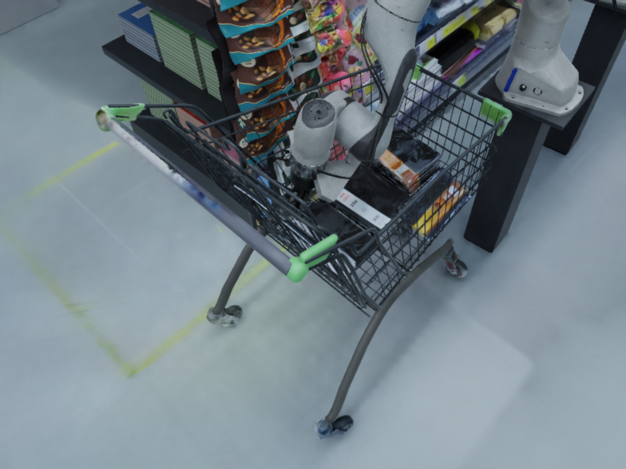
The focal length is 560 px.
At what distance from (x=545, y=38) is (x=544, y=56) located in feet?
0.16

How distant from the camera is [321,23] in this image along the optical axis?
1.38 meters

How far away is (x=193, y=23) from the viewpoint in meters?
1.39

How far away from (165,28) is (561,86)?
112.1 centimetres

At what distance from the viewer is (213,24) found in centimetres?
127.6

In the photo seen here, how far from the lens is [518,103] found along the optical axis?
1.43 meters

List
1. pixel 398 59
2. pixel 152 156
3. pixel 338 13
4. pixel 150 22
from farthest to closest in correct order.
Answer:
pixel 150 22, pixel 338 13, pixel 398 59, pixel 152 156

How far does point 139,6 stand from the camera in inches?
73.19

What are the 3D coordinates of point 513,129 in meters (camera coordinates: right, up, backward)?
(0.553, 0.289, -1.534)

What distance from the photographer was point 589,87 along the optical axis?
4.811 ft

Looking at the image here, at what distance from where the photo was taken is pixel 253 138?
59.62 inches

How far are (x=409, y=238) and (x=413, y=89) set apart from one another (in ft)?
3.40

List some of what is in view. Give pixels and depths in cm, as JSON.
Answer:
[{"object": "black notebook", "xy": [400, 159], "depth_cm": 150.7}, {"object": "black shopping cart", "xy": [104, 115], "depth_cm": 98.8}]

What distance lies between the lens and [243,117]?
1.47m

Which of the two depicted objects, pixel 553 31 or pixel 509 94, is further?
pixel 509 94

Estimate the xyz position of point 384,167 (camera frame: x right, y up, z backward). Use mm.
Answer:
(194, 183, -1513)

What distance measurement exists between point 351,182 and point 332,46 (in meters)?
0.36

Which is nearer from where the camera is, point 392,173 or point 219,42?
point 219,42
